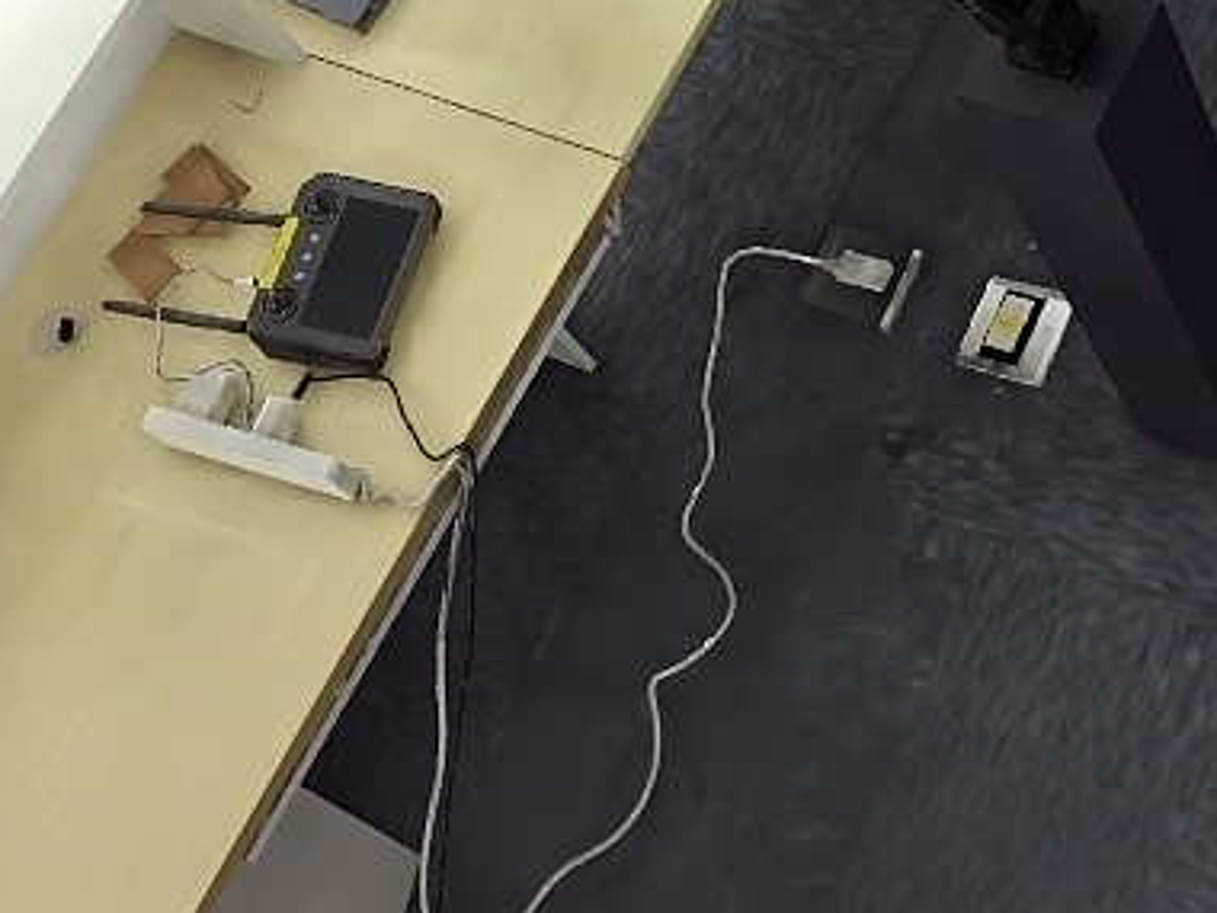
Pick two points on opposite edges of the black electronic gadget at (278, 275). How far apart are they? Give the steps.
Actual size ≈ 15.2 cm
Endpoints: (262, 355), (293, 202)
Size in pixels = √((293 - 262)² + (355 - 202)²) = 156 px
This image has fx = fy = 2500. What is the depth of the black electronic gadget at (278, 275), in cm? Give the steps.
Distance from the camera = focal length × actual size / size in pixels = 2500 × 15.2 / 156 = 243.6 cm
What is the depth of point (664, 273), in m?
3.178
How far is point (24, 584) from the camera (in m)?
2.393
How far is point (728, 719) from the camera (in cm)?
286.1
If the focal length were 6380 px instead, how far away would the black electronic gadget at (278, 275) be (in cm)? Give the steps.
Distance from the camera = focal length × actual size / size in pixels = 6380 × 15.2 / 156 = 621.6 cm
